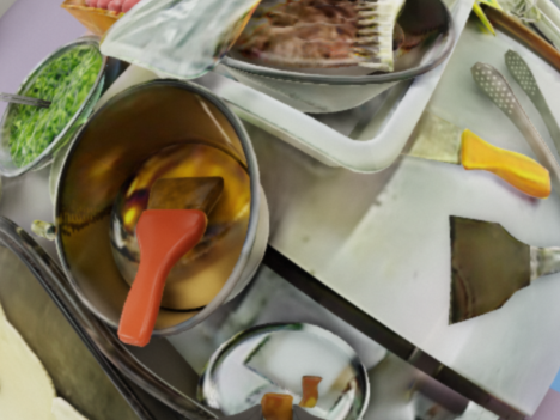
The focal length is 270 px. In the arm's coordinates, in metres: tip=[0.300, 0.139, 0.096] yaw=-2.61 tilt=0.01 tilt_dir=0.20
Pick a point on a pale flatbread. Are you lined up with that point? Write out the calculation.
Pale flatbread: pixel (28, 377)
Going straight down, the gripper lands at: (281, 362)
Error right in the picture ≈ -0.261 m
Error up in the picture ≈ -0.041 m
Picture right, in the arm's axes = (cos(yaw), sin(yaw)) = (cos(-2.61), sin(-2.61)) = (-0.862, -0.507)
Picture up, in the arm's axes = (-sin(yaw), cos(yaw)) = (0.507, -0.862)
Move = error right × picture right + error up × picture up = -0.261 × (-0.862, -0.507) + (-0.041) × (0.507, -0.862) = (0.204, 0.168) m
Goal = tip + move = (0.300, 0.139) + (0.204, 0.168) = (0.504, 0.307) m
Length of the move = √(0.204² + 0.168²) = 0.264 m
Lined up (within 0.02 m)? 0.264 ≥ 0.02, so no
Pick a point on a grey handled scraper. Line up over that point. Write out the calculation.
Grey handled scraper: pixel (497, 261)
Going straight down, the gripper lands at: (281, 362)
Error right in the picture ≈ 0.198 m
Error up in the picture ≈ 0.084 m
Picture right, in the arm's axes = (cos(yaw), sin(yaw)) = (cos(-2.61), sin(-2.61)) = (-0.862, -0.507)
Picture up, in the arm's axes = (-sin(yaw), cos(yaw)) = (0.507, -0.862)
Move = error right × picture right + error up × picture up = 0.198 × (-0.862, -0.507) + 0.084 × (0.507, -0.862) = (-0.128, -0.173) m
Goal = tip + move = (0.300, 0.139) + (-0.128, -0.173) = (0.172, -0.034) m
Length of the move = √((-0.128)² + (-0.173)²) = 0.215 m
Lined up to begin with (within 0.02 m)? 0.215 ≥ 0.02, so no
